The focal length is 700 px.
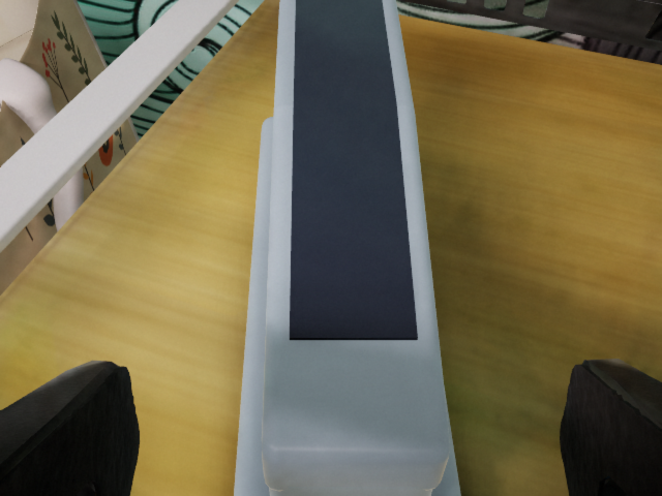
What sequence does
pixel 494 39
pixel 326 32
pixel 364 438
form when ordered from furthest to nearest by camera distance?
pixel 494 39 > pixel 326 32 > pixel 364 438

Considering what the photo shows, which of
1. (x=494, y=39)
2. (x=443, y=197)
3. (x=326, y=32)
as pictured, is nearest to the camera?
(x=326, y=32)

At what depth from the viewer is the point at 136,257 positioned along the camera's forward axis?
0.505 ft

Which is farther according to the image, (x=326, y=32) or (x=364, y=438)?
(x=326, y=32)

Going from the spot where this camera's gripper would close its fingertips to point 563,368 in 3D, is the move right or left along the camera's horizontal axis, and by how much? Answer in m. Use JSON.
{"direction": "right", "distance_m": 0.043}

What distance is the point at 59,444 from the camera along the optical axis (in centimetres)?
6.0

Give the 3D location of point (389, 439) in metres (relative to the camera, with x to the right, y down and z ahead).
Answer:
(0.008, 0.025, 0.091)

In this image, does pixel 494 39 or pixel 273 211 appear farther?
pixel 494 39

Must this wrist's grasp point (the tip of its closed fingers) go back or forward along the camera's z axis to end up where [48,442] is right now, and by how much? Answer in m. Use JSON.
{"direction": "back", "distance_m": 0.024}

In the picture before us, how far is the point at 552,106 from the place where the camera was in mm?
196

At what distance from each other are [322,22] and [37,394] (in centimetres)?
9.7

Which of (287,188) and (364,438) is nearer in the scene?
(364,438)

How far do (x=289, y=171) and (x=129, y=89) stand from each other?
0.061 metres

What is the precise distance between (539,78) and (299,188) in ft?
0.400

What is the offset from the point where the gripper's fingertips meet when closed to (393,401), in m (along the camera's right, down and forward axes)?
(0.007, 0.003, 0.012)

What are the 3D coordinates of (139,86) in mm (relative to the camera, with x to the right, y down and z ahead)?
(-43, -36, 157)

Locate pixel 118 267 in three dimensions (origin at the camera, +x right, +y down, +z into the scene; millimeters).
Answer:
(-46, 4, 152)

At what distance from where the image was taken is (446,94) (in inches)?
7.84

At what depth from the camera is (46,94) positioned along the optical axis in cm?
27.8

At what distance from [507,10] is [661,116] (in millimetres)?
76

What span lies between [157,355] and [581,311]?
0.285 feet

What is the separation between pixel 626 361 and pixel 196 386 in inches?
3.30

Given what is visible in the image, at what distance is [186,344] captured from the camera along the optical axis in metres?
0.138

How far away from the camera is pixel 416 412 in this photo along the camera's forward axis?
0.306 ft

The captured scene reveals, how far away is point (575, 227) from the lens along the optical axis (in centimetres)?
16.3

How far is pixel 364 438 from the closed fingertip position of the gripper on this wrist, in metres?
0.012

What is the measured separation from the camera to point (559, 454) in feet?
0.405
